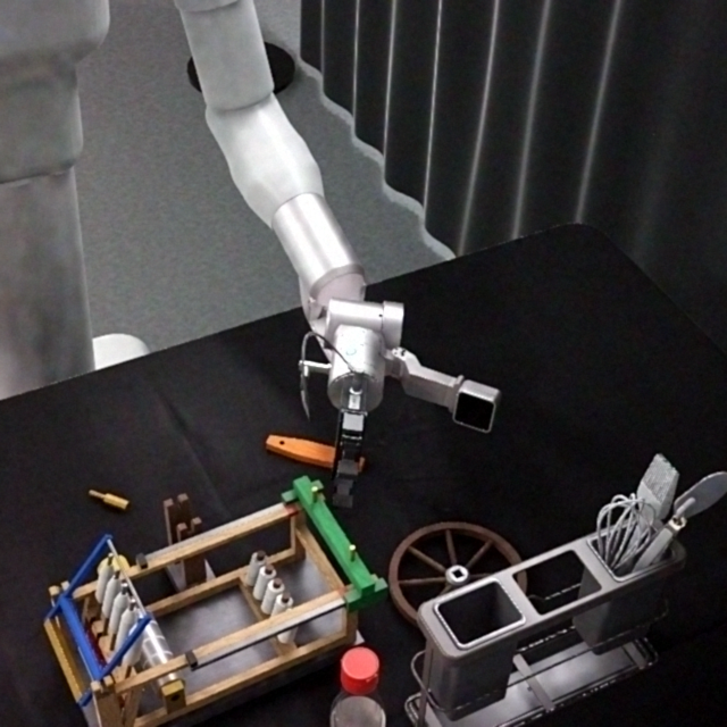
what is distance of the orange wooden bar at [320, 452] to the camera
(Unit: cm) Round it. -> 139 cm from the camera.
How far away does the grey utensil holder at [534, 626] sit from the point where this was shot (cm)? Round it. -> 104 cm, roughly.
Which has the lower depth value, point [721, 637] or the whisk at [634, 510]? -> The whisk at [634, 510] is closest.
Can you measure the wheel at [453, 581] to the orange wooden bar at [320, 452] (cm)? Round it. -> 22 cm
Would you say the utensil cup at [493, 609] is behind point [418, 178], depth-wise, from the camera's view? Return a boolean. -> false
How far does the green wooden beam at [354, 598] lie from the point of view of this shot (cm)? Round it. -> Approximately 114 cm.
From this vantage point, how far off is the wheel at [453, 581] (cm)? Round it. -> 126 cm or so.
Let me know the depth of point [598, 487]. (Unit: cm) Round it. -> Somewhere near 138 cm.
